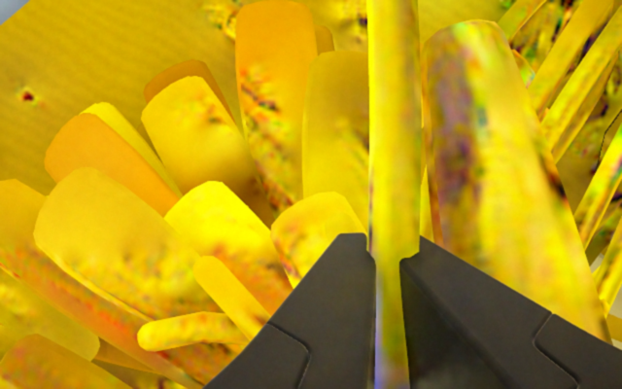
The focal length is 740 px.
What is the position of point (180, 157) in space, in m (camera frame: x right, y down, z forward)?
(-0.042, -0.012, 0.239)

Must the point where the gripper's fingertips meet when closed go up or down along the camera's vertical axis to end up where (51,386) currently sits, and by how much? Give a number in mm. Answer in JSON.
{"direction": "down", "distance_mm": 34}

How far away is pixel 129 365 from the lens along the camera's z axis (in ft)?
0.762

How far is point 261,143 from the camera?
9.37 inches

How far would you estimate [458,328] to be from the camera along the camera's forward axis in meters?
0.073

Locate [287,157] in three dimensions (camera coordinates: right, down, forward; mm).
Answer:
(-8, -12, 237)

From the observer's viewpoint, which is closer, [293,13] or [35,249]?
[35,249]

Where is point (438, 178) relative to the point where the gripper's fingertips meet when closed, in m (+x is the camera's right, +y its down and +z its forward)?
(0.012, -0.013, 0.010)

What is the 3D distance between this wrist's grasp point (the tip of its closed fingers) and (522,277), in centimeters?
2.5

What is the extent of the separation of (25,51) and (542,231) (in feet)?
0.796

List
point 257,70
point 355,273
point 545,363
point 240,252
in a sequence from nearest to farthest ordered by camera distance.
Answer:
point 545,363 → point 355,273 → point 240,252 → point 257,70

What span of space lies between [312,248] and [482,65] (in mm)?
64

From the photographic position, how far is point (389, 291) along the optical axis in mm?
93

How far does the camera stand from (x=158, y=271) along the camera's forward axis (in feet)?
0.584

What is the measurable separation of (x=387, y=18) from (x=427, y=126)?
0.032 meters

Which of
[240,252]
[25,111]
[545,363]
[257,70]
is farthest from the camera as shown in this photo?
[25,111]

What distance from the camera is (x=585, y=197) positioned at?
0.202m

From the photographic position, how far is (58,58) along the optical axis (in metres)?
0.296

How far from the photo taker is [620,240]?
20.1 centimetres

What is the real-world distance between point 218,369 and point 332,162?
0.200 ft

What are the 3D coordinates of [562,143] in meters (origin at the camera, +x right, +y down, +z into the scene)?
(0.070, -0.014, 0.207)

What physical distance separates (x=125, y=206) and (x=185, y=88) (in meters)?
0.071

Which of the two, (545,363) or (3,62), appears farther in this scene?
(3,62)

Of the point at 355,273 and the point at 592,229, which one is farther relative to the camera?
the point at 592,229

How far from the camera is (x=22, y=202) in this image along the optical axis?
19.8 cm

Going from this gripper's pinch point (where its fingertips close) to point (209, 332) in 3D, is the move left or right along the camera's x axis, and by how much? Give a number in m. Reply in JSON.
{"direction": "left", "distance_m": 0.032}

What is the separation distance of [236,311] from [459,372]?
87 millimetres
